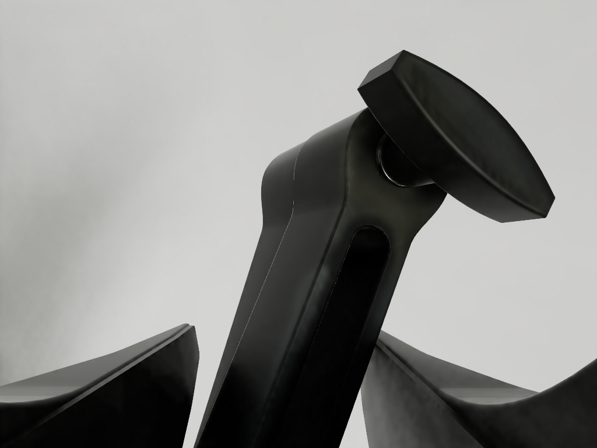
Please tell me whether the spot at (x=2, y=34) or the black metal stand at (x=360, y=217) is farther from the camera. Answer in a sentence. Between the spot at (x=2, y=34) and the black metal stand at (x=360, y=217), the more distant from the lens is the spot at (x=2, y=34).
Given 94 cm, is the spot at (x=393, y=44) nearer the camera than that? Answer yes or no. yes
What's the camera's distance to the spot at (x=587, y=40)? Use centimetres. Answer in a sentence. The depth of the spot at (x=587, y=40) is 49.3 cm.
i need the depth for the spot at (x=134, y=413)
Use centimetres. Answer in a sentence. The depth of the spot at (x=134, y=413) is 8.9 cm.
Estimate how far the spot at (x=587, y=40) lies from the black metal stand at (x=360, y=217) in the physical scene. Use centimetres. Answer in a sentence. The straight-line distance between the black metal stand at (x=360, y=217) and the spot at (x=587, y=40) is 47.6 cm.
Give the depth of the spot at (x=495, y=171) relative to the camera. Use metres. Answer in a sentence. Seen from the camera, the spot at (x=495, y=171) lies at a depth of 0.094 m.
